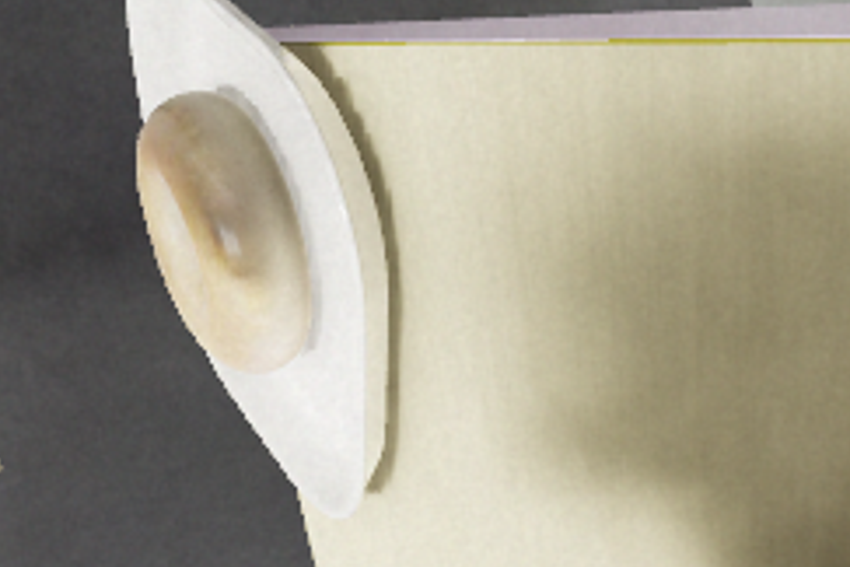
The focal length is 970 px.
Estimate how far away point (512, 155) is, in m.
0.174
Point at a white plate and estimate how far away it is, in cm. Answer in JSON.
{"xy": [278, 92], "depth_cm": 24.4}
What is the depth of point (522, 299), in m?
0.188
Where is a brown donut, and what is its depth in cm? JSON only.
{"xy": [208, 180], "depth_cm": 24.7}
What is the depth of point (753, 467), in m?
0.149
